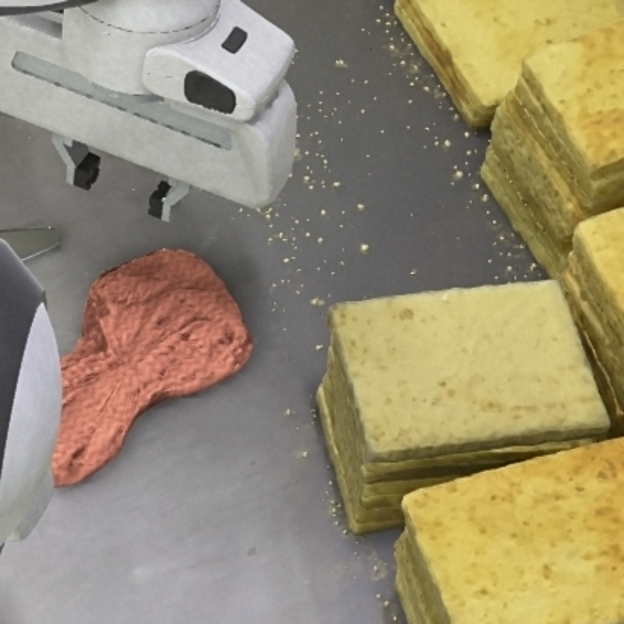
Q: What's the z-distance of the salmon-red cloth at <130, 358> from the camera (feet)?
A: Approximately 4.4 ft.
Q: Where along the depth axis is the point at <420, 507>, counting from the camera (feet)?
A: Approximately 3.8 ft.
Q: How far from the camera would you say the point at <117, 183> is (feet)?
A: Approximately 4.7 ft.
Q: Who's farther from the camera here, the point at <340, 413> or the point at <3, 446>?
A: The point at <340, 413>.
